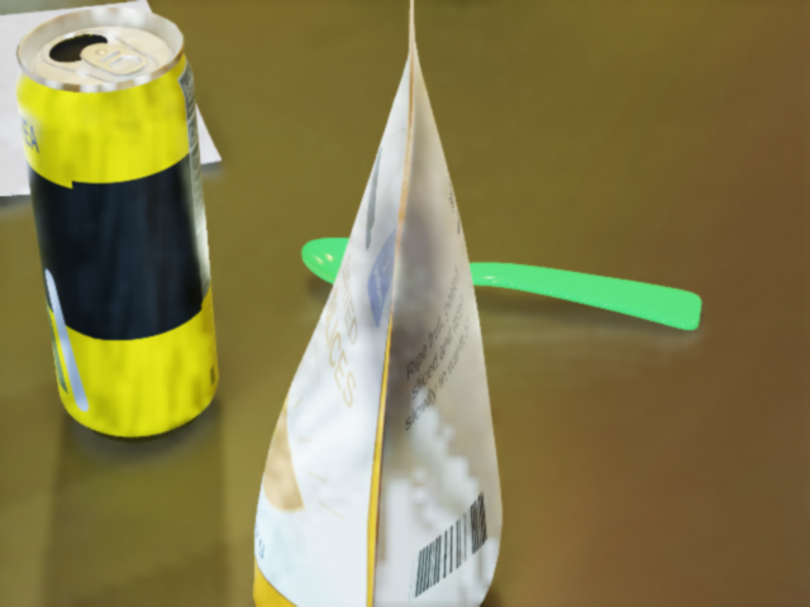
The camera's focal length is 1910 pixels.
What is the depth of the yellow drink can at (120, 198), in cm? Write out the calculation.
Actual size ≈ 14.9 cm
Edge pixels: (93, 9), (155, 439)
Apparent size = √((155 − 93)² + (439 − 9)²) = 434 px
Distance from the camera = focal length × actual size / apparent size = 1910 × 14.9 / 434 = 65.6 cm
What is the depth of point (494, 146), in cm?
83.5
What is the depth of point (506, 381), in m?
0.700
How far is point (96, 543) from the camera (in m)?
0.632
